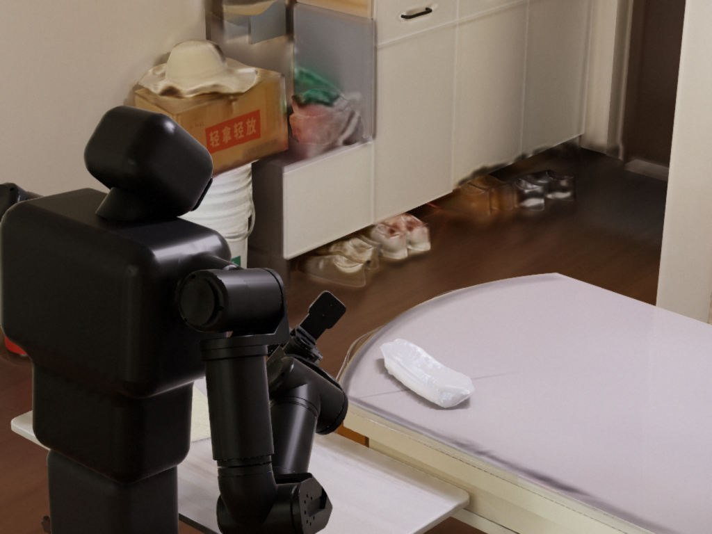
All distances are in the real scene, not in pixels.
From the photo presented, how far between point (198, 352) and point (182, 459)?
20.7 cm

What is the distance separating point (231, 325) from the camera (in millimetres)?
2127

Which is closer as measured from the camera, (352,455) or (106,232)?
(106,232)

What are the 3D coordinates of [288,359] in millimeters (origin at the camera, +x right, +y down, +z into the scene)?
(-103, 140, 2362)

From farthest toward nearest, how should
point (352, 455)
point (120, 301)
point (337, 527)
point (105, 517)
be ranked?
point (352, 455), point (337, 527), point (105, 517), point (120, 301)

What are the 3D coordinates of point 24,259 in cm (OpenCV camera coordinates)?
(-48.1, -1.1, 226.4)

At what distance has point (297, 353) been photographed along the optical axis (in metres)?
2.44

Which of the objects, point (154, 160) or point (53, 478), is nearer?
point (154, 160)

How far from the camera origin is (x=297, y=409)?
7.592 ft

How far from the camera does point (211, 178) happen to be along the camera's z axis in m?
2.31

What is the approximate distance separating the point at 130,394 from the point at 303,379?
0.926 ft

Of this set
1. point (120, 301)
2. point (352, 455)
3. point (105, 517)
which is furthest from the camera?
point (352, 455)

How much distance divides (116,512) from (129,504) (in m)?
0.02

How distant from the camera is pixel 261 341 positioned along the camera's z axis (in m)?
2.14

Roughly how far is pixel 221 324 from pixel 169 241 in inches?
5.97

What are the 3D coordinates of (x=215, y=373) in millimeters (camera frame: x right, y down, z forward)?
(-191, 145, 2124)

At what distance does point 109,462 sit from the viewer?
2273 mm

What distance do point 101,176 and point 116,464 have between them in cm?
42.0

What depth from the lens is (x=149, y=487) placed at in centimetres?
234.8

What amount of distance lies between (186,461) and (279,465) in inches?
20.58

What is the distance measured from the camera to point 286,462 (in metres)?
2.25

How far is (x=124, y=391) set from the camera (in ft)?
7.20
